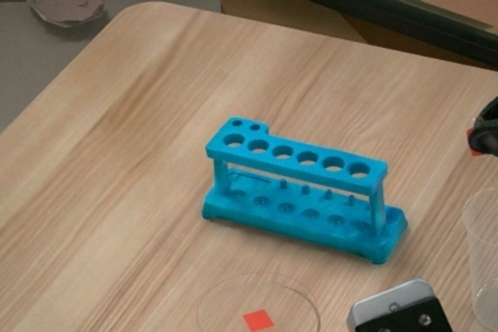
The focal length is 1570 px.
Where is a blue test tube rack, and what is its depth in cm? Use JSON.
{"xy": [328, 221], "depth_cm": 129.1}
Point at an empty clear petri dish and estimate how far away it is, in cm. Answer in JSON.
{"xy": [288, 308], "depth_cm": 123.0}
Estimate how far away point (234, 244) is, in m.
1.298
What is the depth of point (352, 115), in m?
1.429
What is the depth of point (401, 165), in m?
1.367
